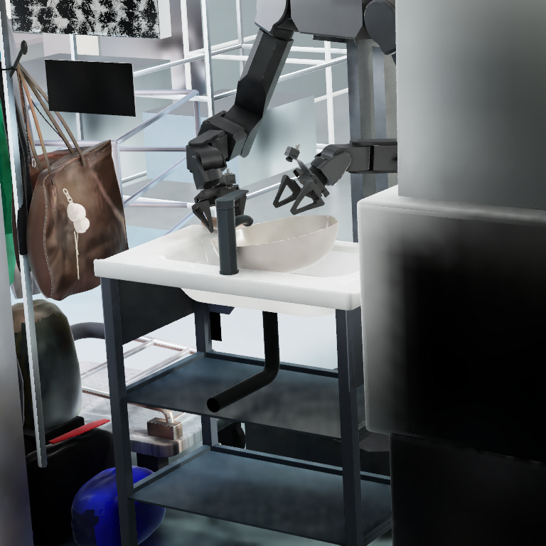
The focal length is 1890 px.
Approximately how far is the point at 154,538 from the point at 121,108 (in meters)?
1.208

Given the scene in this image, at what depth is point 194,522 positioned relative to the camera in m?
4.934

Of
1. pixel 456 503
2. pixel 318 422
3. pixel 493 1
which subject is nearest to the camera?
pixel 493 1

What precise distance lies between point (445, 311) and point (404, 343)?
5.16 inches

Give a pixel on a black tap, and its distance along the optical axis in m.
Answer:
(220, 202), 4.255 m

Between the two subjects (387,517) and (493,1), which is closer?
(493,1)

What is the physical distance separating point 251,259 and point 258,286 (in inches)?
5.20

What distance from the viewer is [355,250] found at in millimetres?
4479

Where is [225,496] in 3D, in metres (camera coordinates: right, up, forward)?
(-0.115, -0.543, 4.583)

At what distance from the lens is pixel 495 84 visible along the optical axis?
3786 mm

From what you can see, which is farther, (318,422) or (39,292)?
(39,292)

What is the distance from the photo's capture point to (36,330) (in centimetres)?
485.1

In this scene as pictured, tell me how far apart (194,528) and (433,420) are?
1.110 metres

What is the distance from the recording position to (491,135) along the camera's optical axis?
3821mm

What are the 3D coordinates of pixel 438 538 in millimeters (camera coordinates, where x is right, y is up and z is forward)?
(355, -570, 4050)

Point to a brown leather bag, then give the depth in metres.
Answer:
[82,221], 4.529 metres

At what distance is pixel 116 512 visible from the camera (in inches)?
183.00

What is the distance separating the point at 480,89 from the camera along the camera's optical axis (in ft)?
12.497

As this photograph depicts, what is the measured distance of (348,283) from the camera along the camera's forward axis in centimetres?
418.4
